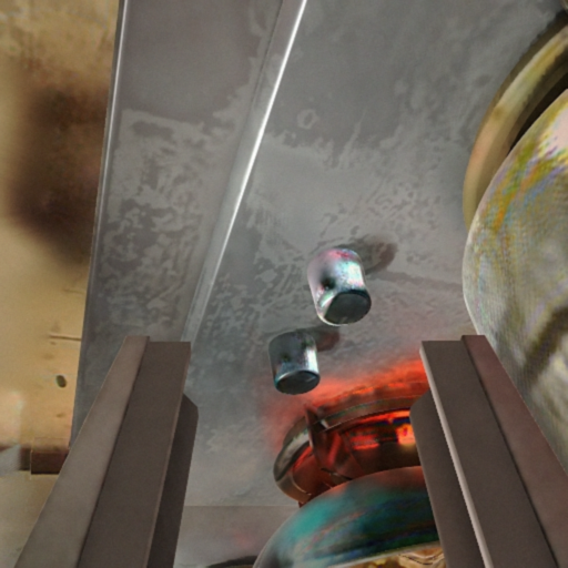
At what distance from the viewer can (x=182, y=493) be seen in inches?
3.83

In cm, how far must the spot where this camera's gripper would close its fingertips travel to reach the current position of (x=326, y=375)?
41.5

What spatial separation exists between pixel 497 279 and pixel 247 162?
0.159 m

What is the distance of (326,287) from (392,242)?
2.44 inches

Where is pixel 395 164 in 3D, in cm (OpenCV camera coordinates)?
(6.9, -7.4, 35.7)

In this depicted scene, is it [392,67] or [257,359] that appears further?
[257,359]

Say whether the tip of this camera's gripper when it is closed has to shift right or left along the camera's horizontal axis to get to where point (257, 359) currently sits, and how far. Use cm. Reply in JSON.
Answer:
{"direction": "left", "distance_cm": 2.6}

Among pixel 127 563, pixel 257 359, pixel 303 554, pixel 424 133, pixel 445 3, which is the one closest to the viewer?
pixel 127 563

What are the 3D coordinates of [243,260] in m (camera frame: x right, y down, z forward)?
(-0.028, -0.017, 0.401)

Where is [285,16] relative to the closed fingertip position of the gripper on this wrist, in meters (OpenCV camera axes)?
(-0.003, -0.150, 0.175)

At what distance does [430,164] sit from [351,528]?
273mm

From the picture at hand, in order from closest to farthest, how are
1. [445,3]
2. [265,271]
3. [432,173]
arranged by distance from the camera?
1. [445,3]
2. [432,173]
3. [265,271]

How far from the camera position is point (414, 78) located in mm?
316

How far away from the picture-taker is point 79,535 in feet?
0.235

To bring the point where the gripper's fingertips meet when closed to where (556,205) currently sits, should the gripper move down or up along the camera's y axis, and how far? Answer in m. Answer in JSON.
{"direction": "up", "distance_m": 0.049}

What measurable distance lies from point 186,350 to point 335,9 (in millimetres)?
236

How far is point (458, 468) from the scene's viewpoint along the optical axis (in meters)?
0.083

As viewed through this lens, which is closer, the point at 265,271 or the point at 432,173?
the point at 432,173

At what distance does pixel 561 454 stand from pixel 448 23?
213 millimetres

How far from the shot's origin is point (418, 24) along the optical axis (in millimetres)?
294

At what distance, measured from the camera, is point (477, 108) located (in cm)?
33.5

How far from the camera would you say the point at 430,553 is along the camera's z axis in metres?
0.444

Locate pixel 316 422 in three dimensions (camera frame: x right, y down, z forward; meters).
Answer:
(0.030, 0.128, 0.538)

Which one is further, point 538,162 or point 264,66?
point 264,66

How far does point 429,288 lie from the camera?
45.0 cm

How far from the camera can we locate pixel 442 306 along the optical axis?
1.537ft

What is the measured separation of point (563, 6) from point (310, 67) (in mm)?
132
